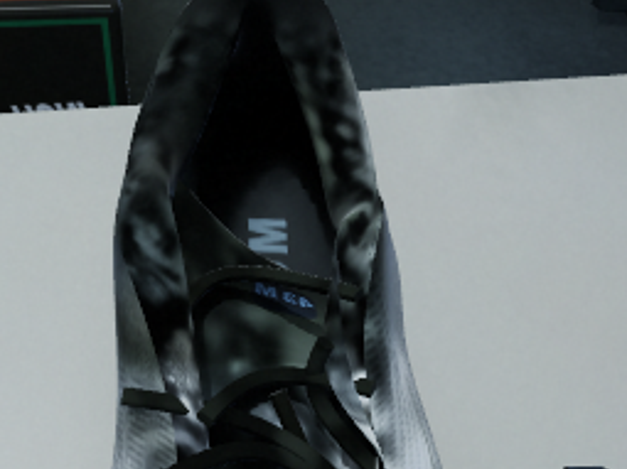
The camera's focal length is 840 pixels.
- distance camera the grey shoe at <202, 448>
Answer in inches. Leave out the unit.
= 7.0
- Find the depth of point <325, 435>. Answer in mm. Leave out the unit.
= 194
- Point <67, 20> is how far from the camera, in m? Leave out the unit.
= 1.004
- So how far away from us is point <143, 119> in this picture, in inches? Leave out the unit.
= 9.4
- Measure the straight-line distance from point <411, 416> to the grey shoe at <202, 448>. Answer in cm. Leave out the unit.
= 5.8
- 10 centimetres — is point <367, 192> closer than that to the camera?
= no
